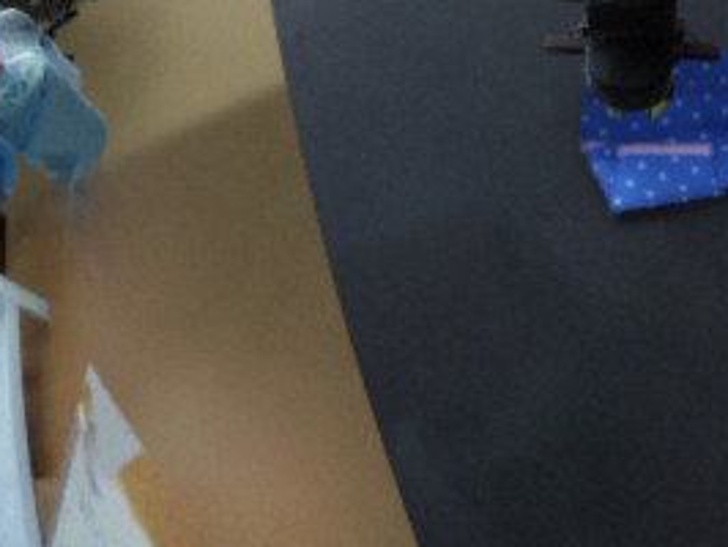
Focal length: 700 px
Q1. From the camera's point of view, how much farther is point x=537, y=493 than point x=614, y=42?
A1. by 16.2 cm

Q2. Need depth of point x=447, y=367 from the camera.
A2. Close to 70.2 cm.

Q3. Work out how far point x=368, y=110 is from the camera's viewpoint.
A3. The camera is 85.2 cm from point x=368, y=110.

